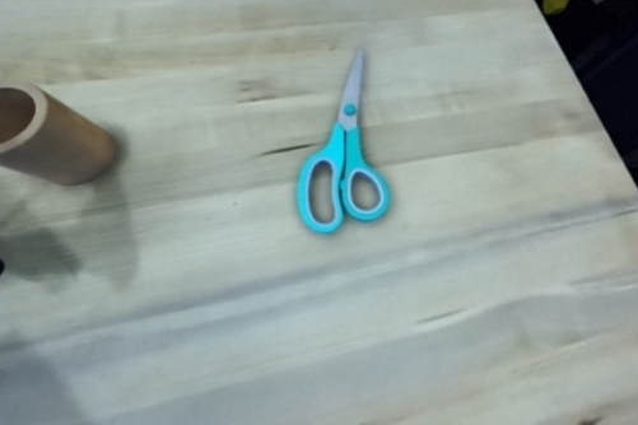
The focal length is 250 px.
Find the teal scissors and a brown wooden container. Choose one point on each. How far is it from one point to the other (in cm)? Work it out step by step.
Teal scissors: pixel (347, 125), depth ≈ 24.3 cm
Brown wooden container: pixel (4, 117), depth ≈ 18.5 cm
Difference in the image plane ≈ 24.8 cm
Depth difference = 24.3 − 18.5 = 5.8 cm
Total distance = √(difference in the image plane² + depth difference²) = √(24.8² + 5.8²) = 25.5 cm
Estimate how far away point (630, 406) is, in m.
0.20
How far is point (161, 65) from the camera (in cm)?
25.4
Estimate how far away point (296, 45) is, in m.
0.28
